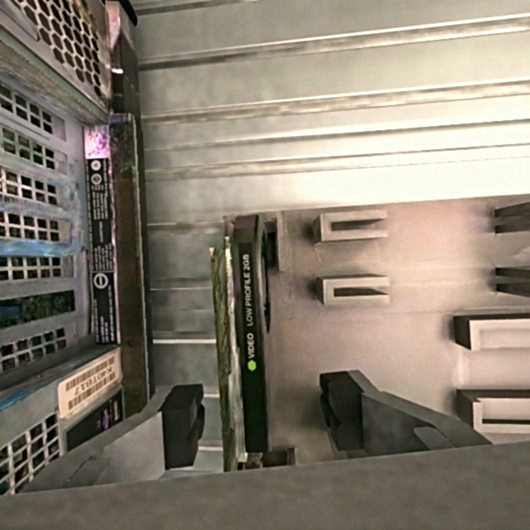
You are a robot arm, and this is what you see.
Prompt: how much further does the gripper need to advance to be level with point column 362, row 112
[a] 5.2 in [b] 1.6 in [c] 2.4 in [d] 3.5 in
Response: [c] 2.4 in

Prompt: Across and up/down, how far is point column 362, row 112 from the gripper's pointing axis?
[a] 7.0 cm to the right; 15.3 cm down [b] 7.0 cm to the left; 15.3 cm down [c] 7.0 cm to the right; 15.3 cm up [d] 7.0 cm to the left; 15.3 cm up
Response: [c] 7.0 cm to the right; 15.3 cm up

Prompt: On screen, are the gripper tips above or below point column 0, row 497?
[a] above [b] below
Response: [a] above

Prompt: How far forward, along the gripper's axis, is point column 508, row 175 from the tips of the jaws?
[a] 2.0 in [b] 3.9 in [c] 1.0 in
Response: [a] 2.0 in

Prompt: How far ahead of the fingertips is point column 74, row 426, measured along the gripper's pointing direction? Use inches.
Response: 1.1 in

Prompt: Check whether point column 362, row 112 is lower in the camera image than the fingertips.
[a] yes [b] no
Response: [b] no

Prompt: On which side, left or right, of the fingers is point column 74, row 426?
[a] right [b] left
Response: [b] left

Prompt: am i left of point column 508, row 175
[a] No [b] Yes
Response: [b] Yes

